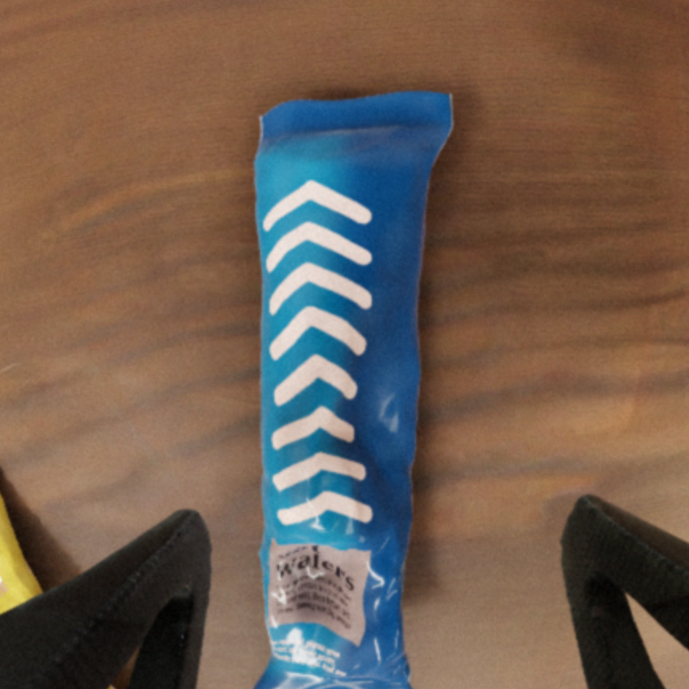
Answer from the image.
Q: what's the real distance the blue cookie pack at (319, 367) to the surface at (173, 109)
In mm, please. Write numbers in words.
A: one hundred thirteen millimetres
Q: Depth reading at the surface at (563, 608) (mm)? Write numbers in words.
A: one hundred forty-nine millimetres
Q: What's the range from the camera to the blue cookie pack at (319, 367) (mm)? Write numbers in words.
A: one hundred eight millimetres
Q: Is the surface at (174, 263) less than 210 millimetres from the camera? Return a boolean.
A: true
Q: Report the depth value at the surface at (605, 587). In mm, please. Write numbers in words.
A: seventy-two millimetres
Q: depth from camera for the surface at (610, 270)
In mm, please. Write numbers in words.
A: one hundred forty-four millimetres
